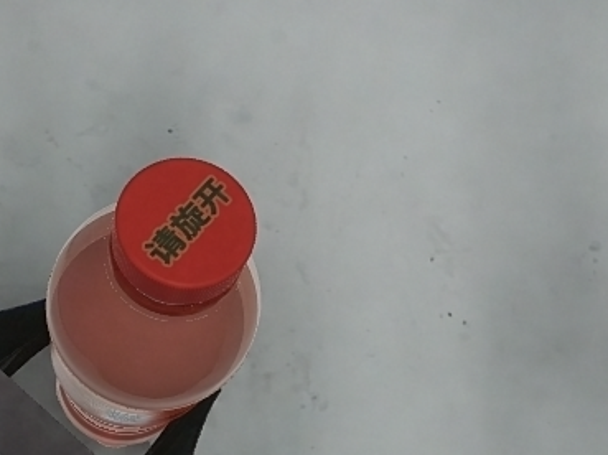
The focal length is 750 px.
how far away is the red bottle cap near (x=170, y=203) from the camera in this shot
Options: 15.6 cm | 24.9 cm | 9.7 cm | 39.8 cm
15.6 cm
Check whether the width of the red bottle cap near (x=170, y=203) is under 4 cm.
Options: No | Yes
Yes
